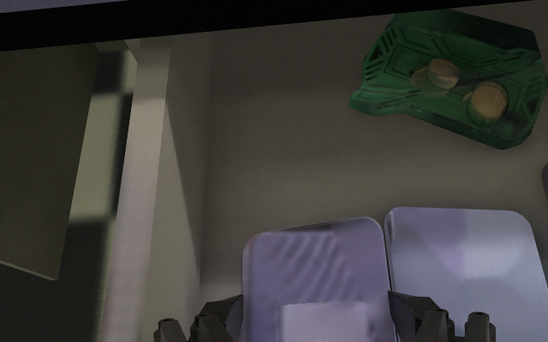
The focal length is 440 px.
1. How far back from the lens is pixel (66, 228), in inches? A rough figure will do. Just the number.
43
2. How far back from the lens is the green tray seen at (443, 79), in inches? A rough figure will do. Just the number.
12
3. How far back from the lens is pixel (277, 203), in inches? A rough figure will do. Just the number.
12
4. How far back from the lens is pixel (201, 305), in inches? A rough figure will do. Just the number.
11
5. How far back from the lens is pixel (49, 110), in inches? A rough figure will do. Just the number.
41
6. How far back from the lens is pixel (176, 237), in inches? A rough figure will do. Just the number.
9
